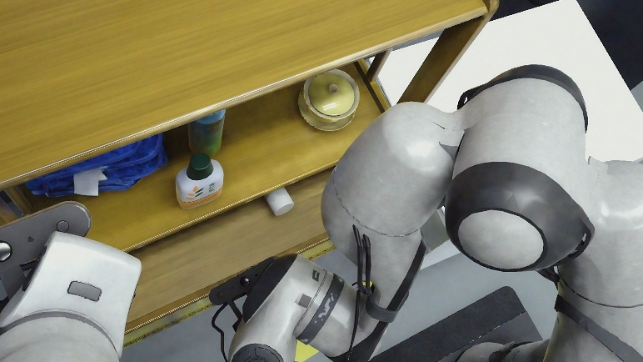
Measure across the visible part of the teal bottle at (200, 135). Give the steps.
Real span ≈ 5.4 cm
Edges: (188, 135), (221, 135)
Span in pixels = 221 - 188 = 33 px
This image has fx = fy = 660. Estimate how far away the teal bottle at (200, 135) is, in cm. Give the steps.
Distance = focal length · real span / span in pixels = 660 · 5.4 / 33 = 108.0 cm
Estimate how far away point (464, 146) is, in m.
0.58
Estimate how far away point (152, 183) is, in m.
1.09
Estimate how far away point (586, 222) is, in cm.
52.7
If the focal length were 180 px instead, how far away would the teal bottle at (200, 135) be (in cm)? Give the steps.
Distance = focal length · real span / span in pixels = 180 · 5.4 / 33 = 29.5 cm
